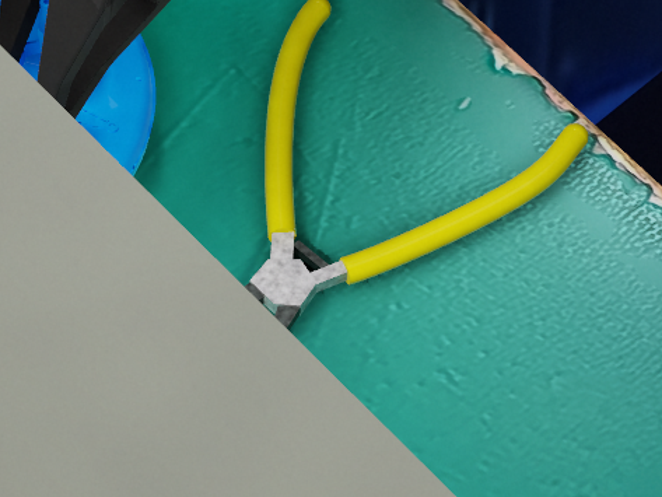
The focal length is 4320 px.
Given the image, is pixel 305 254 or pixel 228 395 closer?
pixel 228 395

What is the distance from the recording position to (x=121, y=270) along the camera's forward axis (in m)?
0.913

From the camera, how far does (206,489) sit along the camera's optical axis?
88.1cm

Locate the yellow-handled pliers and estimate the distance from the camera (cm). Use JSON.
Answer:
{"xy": [287, 298], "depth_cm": 150.0}

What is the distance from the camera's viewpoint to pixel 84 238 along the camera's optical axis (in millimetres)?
918

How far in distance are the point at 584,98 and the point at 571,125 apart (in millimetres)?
907

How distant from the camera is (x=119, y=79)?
151.7 cm

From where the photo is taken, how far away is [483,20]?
2307 millimetres

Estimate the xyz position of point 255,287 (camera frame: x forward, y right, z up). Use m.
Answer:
(1.504, -0.026, -0.014)

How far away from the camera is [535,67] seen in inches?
93.85

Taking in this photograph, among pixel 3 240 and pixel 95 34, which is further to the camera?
pixel 95 34

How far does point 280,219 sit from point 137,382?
2.044 feet

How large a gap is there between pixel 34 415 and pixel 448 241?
0.637 metres

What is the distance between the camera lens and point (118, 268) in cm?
91.3

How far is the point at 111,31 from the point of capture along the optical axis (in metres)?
1.430

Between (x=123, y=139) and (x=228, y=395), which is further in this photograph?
(x=123, y=139)

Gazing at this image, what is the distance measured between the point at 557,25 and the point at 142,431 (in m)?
1.498

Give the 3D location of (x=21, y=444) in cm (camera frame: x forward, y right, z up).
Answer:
(88.7, -6.4, -4.0)
